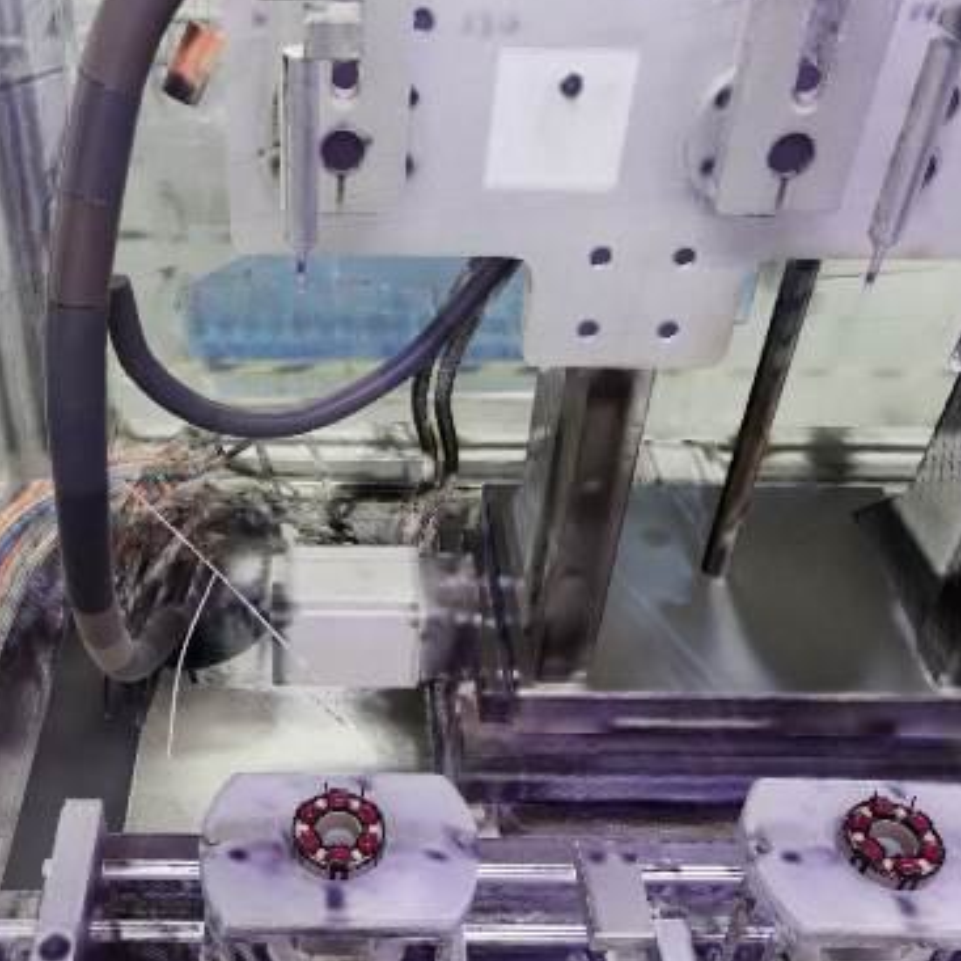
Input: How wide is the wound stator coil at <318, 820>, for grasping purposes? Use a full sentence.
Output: Side to side, the width of the wound stator coil at <318, 820> is about 2.7 centimeters.
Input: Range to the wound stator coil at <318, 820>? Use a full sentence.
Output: The distance from the camera to the wound stator coil at <318, 820> comes out to 33.3 centimeters.
